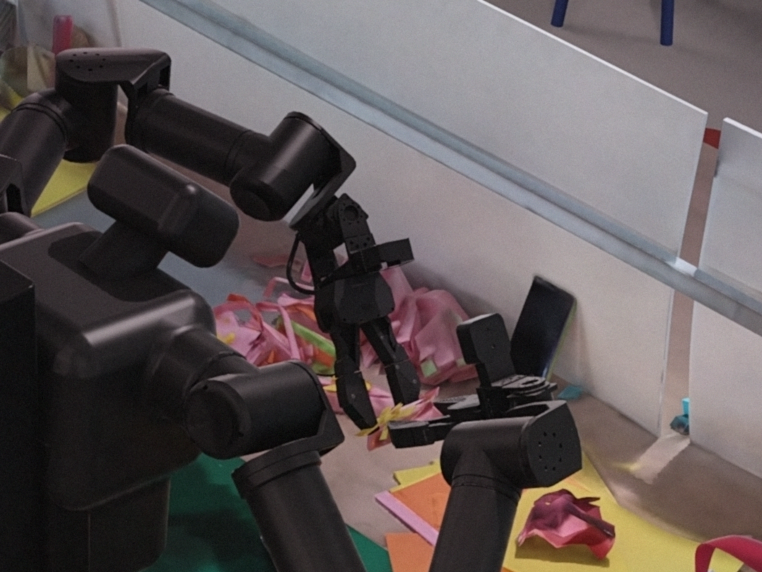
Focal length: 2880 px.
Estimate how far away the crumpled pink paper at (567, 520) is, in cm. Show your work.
Actual size: about 10.7 cm
Opposite edges: (528, 514), (614, 529)
Size in the image = sqrt((614 - 528)^2 + (529 - 514)^2) = 87 px
Distance = focal length * actual size / size in the image = 2880 * 10.7 / 87 = 354.2 cm
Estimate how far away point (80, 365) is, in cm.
296.6
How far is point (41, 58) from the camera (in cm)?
427.3
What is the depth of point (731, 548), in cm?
328.5
